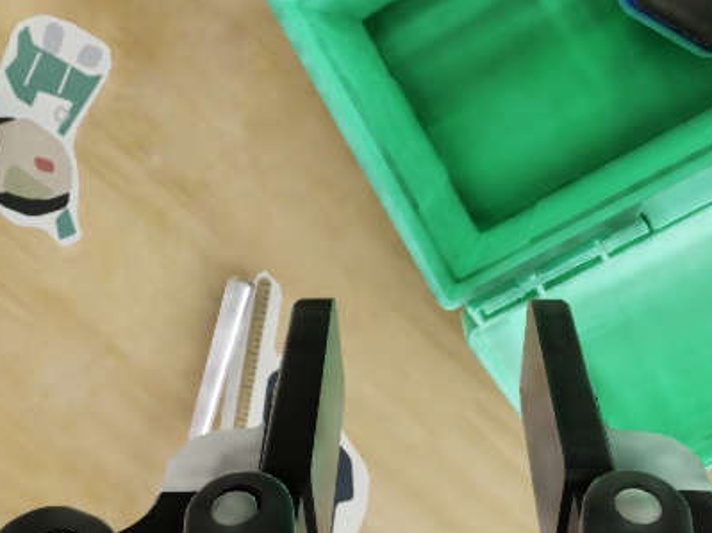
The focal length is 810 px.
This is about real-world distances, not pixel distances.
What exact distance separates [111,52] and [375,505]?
0.154 m

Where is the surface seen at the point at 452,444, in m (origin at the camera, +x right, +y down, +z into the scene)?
(0.029, 0.053, 0.239)

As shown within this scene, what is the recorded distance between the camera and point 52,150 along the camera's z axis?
247 millimetres

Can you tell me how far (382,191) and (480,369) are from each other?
0.085m

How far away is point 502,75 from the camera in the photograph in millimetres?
213

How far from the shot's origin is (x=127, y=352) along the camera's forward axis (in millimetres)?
255

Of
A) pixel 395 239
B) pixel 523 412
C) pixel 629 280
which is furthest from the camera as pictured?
pixel 395 239

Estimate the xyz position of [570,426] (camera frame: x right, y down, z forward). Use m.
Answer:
(0.027, 0.020, 0.100)

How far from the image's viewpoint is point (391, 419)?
0.241 meters

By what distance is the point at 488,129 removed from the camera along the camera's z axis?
21.6cm

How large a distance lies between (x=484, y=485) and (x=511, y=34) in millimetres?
129

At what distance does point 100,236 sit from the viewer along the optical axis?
24.9 cm

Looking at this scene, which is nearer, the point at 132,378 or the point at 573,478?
the point at 573,478

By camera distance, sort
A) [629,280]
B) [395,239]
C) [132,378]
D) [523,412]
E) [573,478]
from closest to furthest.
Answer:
[573,478], [523,412], [629,280], [395,239], [132,378]

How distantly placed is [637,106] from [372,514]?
14.2 cm

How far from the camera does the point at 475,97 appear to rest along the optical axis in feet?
0.707

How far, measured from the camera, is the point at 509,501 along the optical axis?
0.784 ft

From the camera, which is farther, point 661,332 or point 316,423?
point 661,332

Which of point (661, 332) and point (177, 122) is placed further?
point (177, 122)

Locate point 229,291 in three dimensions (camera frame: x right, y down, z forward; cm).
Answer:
(-3.6, 0.7, 23.5)

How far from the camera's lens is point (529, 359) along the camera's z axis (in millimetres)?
125

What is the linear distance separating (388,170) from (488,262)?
0.099 feet
